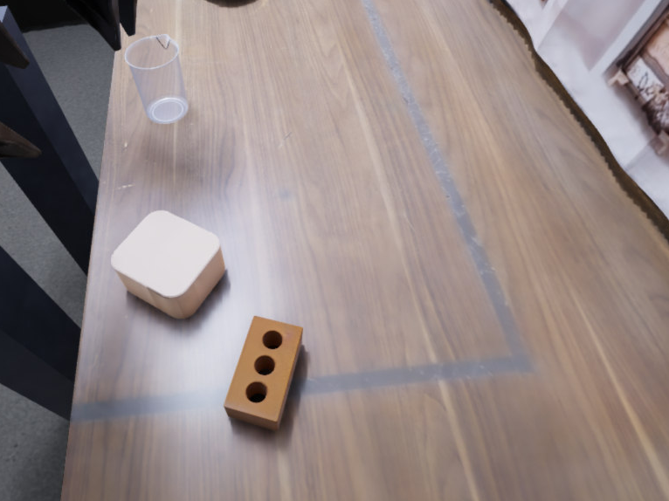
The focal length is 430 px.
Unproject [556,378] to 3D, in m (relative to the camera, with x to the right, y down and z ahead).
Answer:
(0.220, 0.136, 0.485)

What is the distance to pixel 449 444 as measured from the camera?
430 mm

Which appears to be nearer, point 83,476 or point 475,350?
point 83,476

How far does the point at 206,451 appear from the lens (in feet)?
1.29

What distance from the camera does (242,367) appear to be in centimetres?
40.9

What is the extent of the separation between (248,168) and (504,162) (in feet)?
1.15

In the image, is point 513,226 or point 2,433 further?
point 2,433

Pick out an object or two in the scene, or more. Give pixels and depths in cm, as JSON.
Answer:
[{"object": "pale box", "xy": [171, 281], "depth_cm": 44.2}, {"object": "clear measuring cup", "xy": [157, 61], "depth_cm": 64.6}, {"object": "orange brown block", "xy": [266, 384], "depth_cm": 40.3}]

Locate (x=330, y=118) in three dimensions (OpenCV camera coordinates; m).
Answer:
(-0.016, -0.194, 0.693)

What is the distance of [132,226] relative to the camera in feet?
1.78

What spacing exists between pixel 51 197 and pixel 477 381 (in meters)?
1.11

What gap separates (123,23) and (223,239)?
1.018 feet

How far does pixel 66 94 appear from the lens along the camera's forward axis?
79.07 inches

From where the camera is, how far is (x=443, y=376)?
0.47 m

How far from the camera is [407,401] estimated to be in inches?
17.71

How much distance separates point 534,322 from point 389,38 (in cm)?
54.7

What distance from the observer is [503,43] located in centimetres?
82.8

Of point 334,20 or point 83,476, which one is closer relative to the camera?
point 83,476
